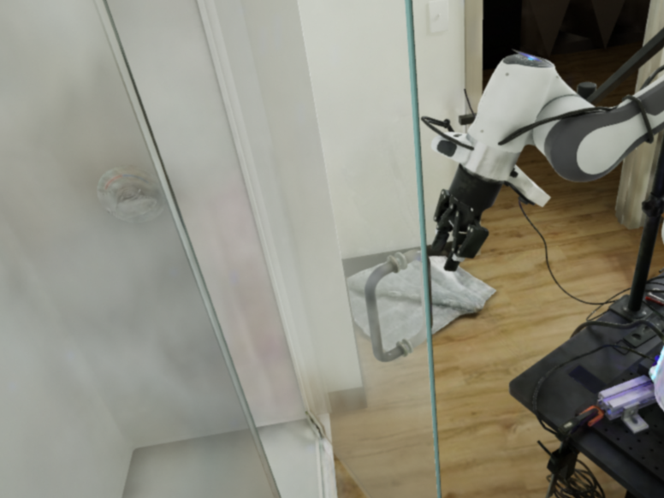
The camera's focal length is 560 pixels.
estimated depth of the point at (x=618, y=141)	0.73 metres
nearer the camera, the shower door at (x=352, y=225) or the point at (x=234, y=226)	the shower door at (x=352, y=225)
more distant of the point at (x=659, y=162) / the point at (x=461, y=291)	the point at (x=461, y=291)
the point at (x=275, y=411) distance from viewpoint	2.08 metres
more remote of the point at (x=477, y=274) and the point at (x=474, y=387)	the point at (x=477, y=274)
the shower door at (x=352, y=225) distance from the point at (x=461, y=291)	1.62 metres
